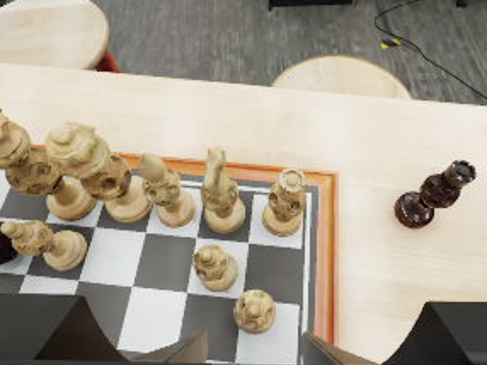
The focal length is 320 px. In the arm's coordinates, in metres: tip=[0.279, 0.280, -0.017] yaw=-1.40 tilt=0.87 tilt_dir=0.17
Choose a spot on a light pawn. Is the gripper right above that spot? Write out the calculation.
Light pawn: at (249, 312)
Going straight down, the gripper lands at: (255, 334)
Offset right in the image ≈ -0.003 m
Offset up in the image ≈ 0.011 m
Image right, in the arm's axes = (cos(yaw), sin(yaw)) = (cos(-1.40), sin(-1.40)) = (0.170, -0.985)
Image up, in the arm's axes = (-sin(yaw), cos(yaw)) = (0.985, 0.170)
Move = offset right × image right + offset up × image up = -0.003 × (0.170, -0.985) + 0.011 × (0.985, 0.170) = (0.010, 0.005) m
Goal = tip + move = (0.279, 0.280) + (0.010, 0.005) = (0.289, 0.285) m
Distance to move = √(0.010² + 0.005²) = 0.011 m
Lined up (within 0.02 m)? 0.011 < 0.02, so yes
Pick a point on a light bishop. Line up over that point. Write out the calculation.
Light bishop: at (169, 198)
Going straight down, the gripper lands at: (255, 334)
Offset right in the image ≈ -0.057 m
Offset up in the image ≈ 0.078 m
Image right, in the arm's axes = (cos(yaw), sin(yaw)) = (cos(-1.40), sin(-1.40)) = (0.170, -0.985)
Image up, in the arm's axes = (-sin(yaw), cos(yaw)) = (0.985, 0.170)
Move = offset right × image right + offset up × image up = -0.057 × (0.170, -0.985) + 0.078 × (0.985, 0.170) = (0.067, 0.069) m
Goal = tip + move = (0.279, 0.280) + (0.067, 0.069) = (0.346, 0.349) m
Distance to move = √(0.067² + 0.069²) = 0.096 m
Lined up before the move (within 0.02 m)? 0.096 ≥ 0.02, so no
